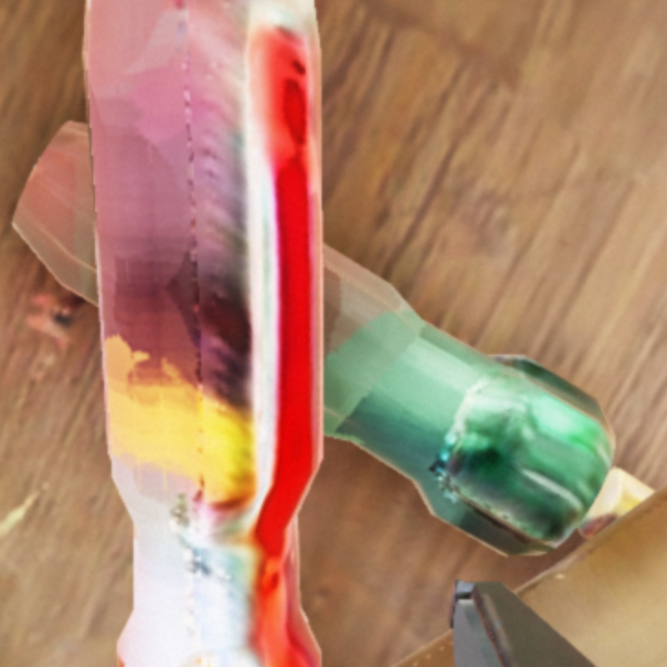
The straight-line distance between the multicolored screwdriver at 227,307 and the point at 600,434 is 5.7 cm.
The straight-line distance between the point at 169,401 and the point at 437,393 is 4.0 cm.
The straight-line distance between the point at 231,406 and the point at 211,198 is 2.2 cm.
